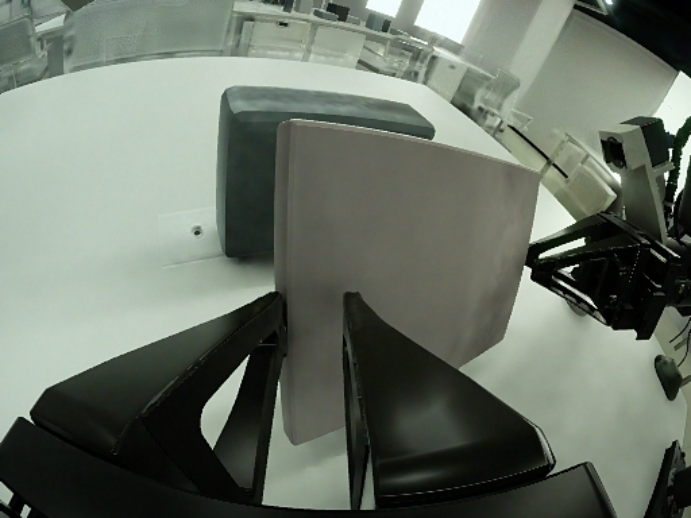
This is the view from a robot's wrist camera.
For the TCP to aim directly at the surface at 355,188, the required in-plane correction is 1.4cm right and 3.7cm up.
Seen from the camera, the surface at 528,259 lies at a depth of 18.9cm.
With respect to the gripper tips, the lateral displacement of the surface at 533,194 is 13.4cm right.
Taken left-right from the claw, the surface at 528,259 is located 14.2cm right.
Only counting the approach direction, the surface at 355,188 is forward of the fingertip plane by 1.3cm.
Along the tool axis, the surface at 533,194 sits beyond the tool tip by 8.9cm.
